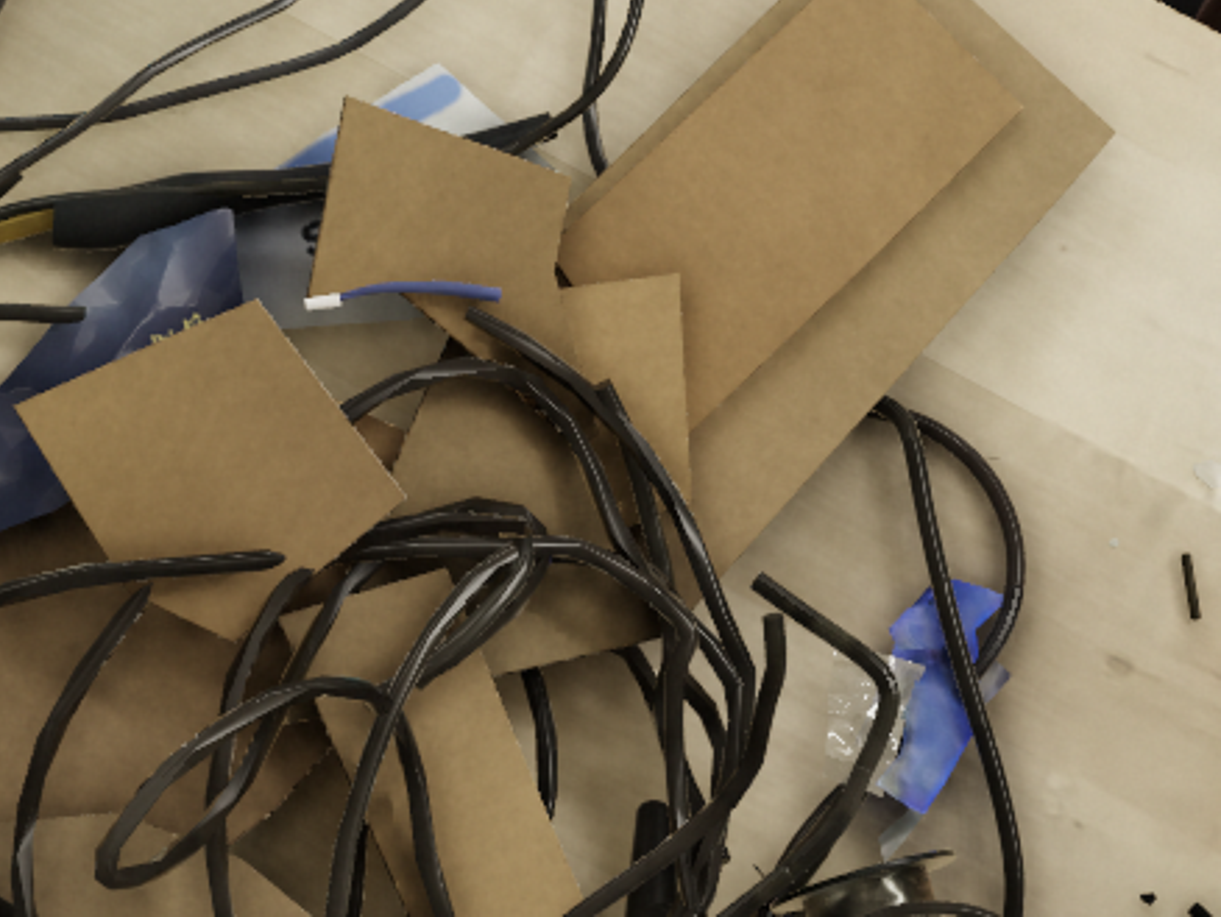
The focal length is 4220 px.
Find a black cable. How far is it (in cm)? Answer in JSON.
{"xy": [935, 564], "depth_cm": 123.0}
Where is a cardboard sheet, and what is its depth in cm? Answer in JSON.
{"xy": [851, 65], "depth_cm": 125.4}
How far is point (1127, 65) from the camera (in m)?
1.296
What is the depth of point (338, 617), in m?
1.187
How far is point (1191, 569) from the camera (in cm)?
125.2
